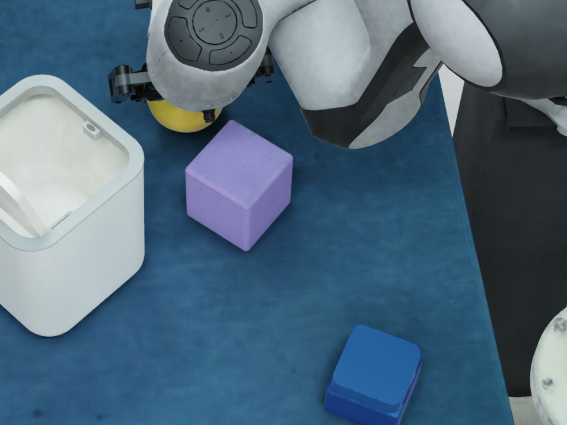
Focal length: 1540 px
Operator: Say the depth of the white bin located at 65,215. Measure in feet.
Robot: 4.1 ft
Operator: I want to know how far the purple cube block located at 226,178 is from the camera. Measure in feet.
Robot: 4.5 ft
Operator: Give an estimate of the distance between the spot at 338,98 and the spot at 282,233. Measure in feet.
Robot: 1.0 ft
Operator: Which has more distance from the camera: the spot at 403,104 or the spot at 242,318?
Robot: The spot at 242,318
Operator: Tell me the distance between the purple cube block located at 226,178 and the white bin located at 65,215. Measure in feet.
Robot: 0.6 ft
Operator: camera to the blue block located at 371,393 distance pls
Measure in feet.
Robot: 4.2 ft
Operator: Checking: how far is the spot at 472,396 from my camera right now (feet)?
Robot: 4.4 ft
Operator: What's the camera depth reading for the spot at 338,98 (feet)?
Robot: 3.7 ft
